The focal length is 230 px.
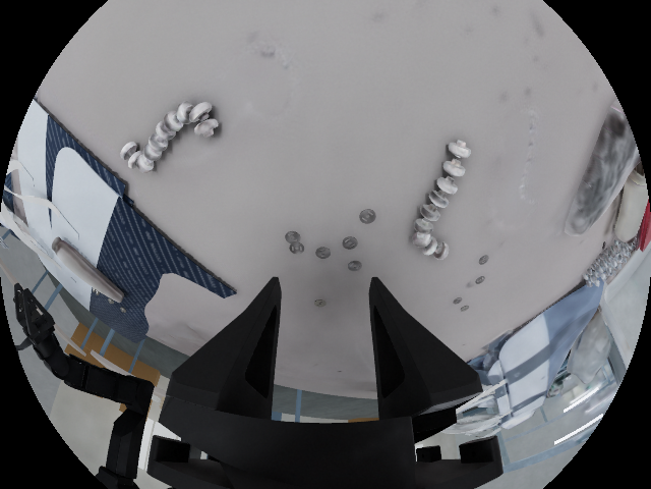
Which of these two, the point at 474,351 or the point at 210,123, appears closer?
the point at 210,123

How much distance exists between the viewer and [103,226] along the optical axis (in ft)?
0.534

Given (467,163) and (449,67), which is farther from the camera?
(467,163)

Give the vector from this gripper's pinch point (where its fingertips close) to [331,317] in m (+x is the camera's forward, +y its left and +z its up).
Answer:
(0.128, -0.007, -0.062)

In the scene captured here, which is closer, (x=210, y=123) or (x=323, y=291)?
(x=210, y=123)

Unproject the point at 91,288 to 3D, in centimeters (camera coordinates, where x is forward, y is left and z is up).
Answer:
(24.9, 43.6, -8.2)

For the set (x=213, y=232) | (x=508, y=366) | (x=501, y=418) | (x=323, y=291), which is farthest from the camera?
(x=501, y=418)

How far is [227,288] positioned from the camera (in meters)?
0.217

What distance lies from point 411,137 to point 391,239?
8.3cm

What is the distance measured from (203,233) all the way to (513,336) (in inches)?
20.07

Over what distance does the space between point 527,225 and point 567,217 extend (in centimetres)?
7.7

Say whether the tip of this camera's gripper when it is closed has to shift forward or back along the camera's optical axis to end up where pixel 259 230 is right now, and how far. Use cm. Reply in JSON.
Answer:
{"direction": "forward", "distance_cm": 5.3}

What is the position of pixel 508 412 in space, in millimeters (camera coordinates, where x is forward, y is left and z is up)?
(354, -512, -469)

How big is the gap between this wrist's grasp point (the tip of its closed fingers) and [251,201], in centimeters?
8.5

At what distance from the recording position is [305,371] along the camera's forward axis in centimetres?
37.5

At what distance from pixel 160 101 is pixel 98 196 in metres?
0.127

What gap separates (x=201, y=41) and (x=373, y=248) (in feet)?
0.655

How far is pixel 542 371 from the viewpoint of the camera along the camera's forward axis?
289 millimetres

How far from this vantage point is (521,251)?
0.597 feet

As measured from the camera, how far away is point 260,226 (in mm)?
172

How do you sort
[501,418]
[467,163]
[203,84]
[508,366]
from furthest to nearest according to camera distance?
[501,418], [508,366], [467,163], [203,84]

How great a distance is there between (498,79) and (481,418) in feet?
2.473

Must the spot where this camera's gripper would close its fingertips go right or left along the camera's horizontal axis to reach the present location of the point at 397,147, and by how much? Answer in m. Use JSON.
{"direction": "right", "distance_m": 0.046}

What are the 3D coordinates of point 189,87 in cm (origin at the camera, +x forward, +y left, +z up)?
(10.2, 8.8, 10.2)

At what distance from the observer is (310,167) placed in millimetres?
142

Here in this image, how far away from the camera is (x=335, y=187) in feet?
0.494

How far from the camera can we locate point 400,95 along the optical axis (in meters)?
0.109
